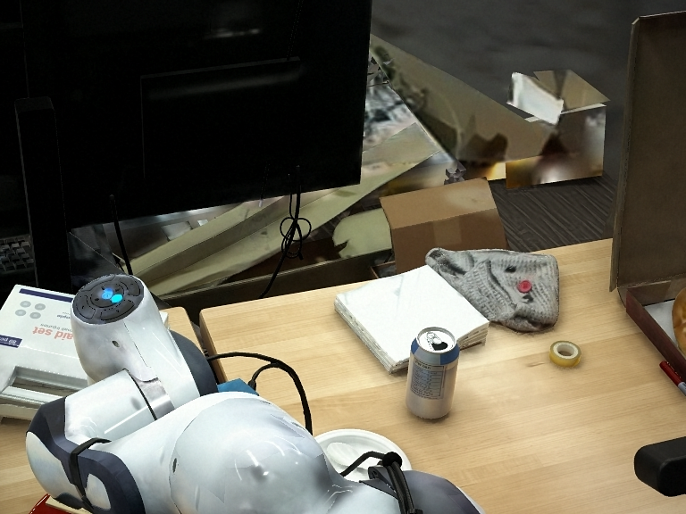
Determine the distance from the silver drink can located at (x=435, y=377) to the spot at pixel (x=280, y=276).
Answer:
about 1.61 metres
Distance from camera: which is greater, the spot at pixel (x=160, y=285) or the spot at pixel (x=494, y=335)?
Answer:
the spot at pixel (x=160, y=285)
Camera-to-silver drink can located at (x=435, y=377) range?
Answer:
about 1.68 metres
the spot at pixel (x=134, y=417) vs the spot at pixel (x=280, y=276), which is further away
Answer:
the spot at pixel (x=280, y=276)
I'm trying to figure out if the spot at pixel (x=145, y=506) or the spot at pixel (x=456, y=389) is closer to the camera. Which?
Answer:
the spot at pixel (x=145, y=506)
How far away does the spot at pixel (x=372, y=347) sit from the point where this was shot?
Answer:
about 1.82 metres
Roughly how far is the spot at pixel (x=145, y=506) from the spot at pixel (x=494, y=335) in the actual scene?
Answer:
about 0.99 metres
